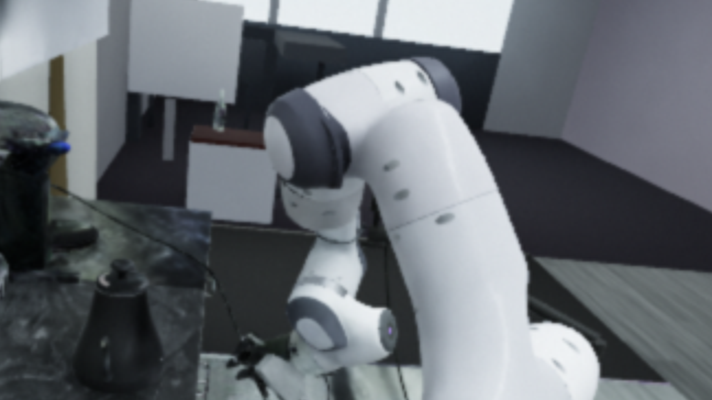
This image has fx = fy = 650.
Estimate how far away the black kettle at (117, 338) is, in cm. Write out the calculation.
Real size ≈ 15.5 cm
Endpoints: (117, 295), (117, 392)
Size in the image = 392 − 295 = 97 px
Distance = focal length × real size / size in the image = 650 × 15.5 / 97 = 103.9 cm
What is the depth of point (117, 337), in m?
1.003
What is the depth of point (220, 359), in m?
2.783
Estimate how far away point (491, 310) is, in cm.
56.1
